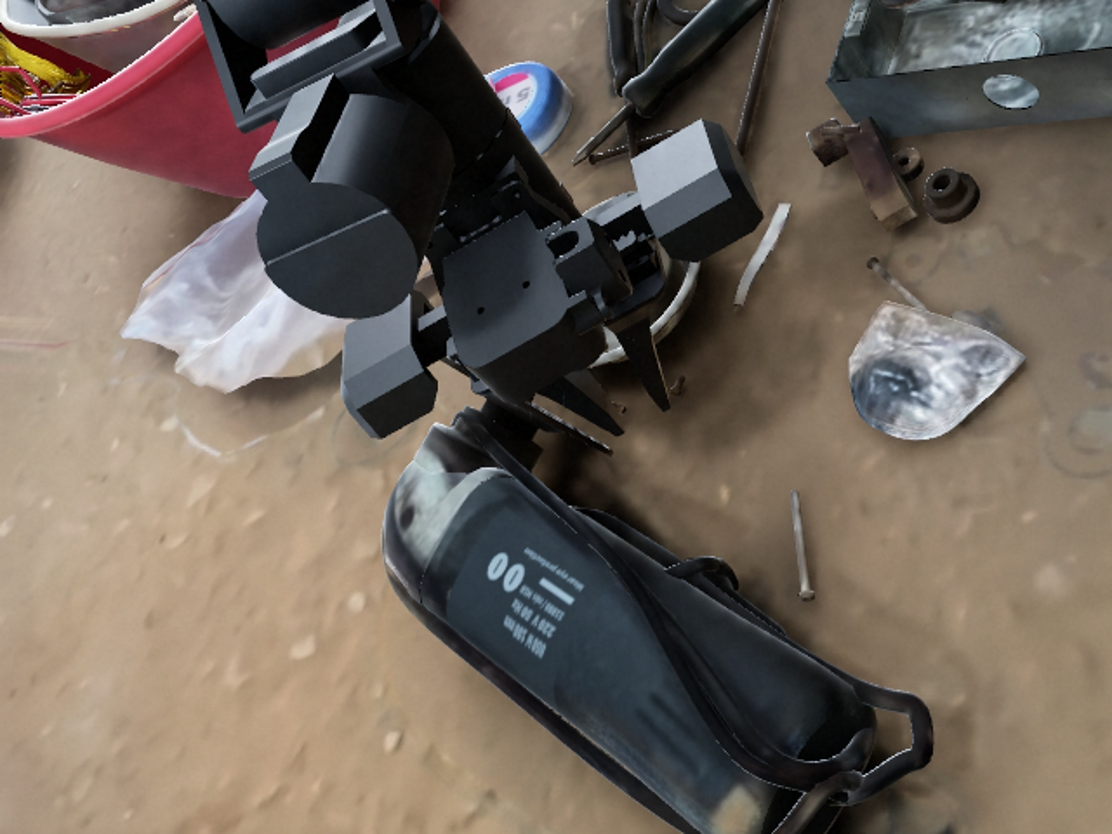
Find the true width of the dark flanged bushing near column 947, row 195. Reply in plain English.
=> I'd say 2.4 cm.
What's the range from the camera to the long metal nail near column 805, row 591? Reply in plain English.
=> That's 70.9 cm.
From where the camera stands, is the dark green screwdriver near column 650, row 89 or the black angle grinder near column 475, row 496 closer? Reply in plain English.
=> The black angle grinder is in front.
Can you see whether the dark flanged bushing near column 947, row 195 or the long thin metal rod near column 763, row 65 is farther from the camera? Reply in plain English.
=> Farther: the long thin metal rod
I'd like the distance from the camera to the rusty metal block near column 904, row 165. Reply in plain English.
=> Maybe 80.5 cm.
